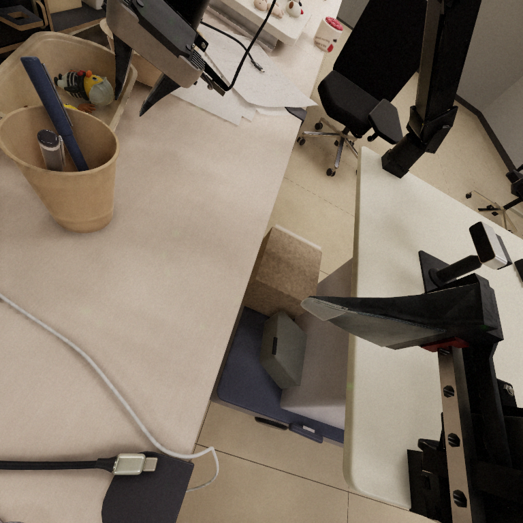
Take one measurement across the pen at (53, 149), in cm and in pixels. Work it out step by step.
Actual size ≈ 1.3 cm
Endpoints: (42, 153), (63, 146)
Apparent size = sqrt((63 - 42)^2 + (153 - 146)^2) = 22 px
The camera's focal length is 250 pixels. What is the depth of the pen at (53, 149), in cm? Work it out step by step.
Distance = focal length * actual size / apparent size = 250 * 1.3 / 22 = 14.8 cm
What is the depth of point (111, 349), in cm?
21.7
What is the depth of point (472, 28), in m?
0.35
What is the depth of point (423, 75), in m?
0.43
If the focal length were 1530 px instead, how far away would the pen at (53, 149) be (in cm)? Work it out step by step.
Distance = focal length * actual size / apparent size = 1530 * 1.3 / 22 = 90.4 cm
